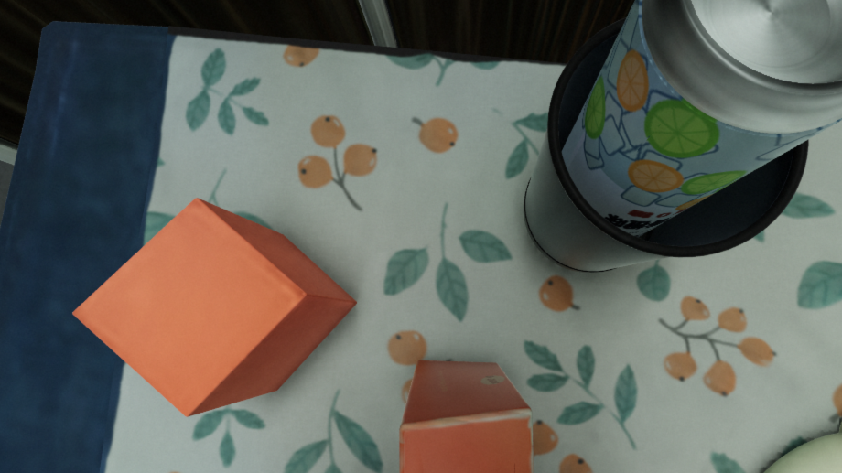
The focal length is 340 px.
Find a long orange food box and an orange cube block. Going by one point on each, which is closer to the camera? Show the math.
Long orange food box: at (465, 454), depth ≈ 12.0 cm
Orange cube block: at (226, 299), depth ≈ 14.3 cm
Comparison: 12.0 < 14.3
Closer to the camera: long orange food box
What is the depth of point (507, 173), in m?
0.22
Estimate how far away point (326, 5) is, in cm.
49.5
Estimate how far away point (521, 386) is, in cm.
20.4
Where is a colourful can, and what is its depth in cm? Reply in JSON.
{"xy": [734, 6], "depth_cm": 7.6}
